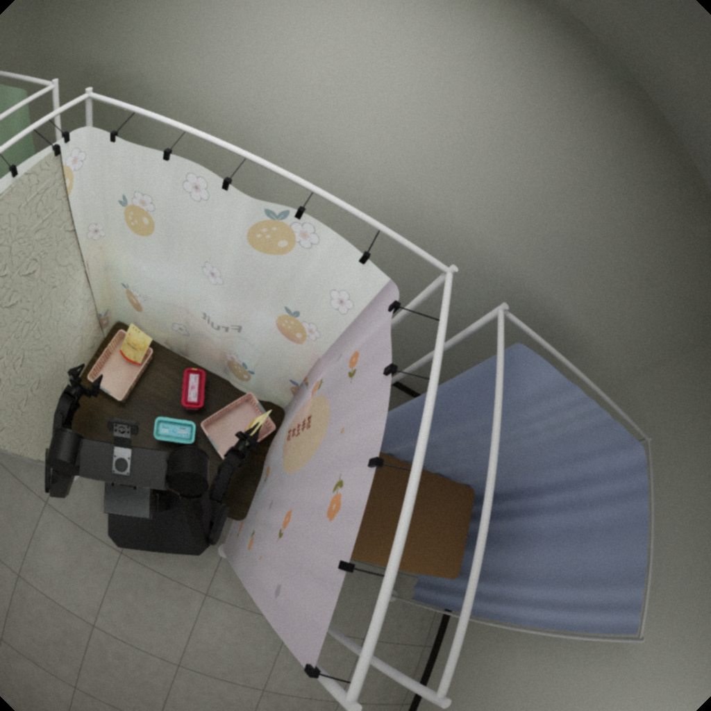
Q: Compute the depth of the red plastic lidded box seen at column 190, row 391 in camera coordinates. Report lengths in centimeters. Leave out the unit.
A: 138
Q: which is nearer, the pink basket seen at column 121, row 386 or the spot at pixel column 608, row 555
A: spot at pixel column 608, row 555
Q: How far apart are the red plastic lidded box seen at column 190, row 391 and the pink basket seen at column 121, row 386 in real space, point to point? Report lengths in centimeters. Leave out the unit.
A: 36
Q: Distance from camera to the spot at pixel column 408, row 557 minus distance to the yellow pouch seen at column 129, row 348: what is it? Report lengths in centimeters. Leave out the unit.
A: 27
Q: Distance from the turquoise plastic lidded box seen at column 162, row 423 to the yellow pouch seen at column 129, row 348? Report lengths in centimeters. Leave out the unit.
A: 40
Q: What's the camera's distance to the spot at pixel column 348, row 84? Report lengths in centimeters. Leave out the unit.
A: 113
